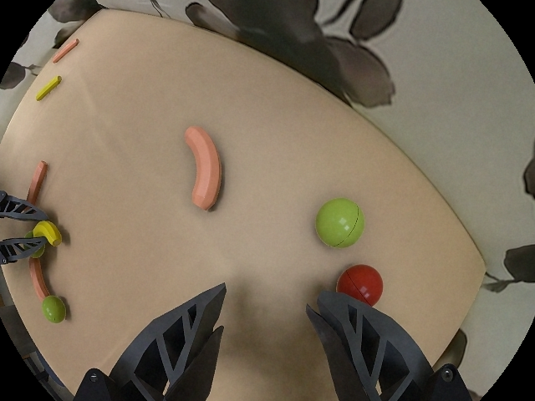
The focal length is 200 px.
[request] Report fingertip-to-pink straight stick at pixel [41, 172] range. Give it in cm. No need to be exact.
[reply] approx. 32 centimeters
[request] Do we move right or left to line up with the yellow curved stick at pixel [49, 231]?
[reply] left
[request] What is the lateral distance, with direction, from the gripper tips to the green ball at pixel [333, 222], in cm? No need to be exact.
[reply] right 4 centimeters
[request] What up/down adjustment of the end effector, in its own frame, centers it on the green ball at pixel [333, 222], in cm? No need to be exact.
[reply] up 2 centimeters
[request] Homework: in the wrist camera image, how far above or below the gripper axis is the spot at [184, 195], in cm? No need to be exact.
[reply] up 2 centimeters
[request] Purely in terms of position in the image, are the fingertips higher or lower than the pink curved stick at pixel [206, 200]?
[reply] lower
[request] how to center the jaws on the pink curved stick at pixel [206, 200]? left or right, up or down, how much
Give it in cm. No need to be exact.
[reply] left 4 centimeters, up 3 centimeters
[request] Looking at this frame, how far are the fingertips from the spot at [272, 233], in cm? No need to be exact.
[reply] approx. 6 centimeters
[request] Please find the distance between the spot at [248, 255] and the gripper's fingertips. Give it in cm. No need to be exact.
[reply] approx. 6 centimeters
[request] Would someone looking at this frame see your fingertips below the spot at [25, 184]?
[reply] yes
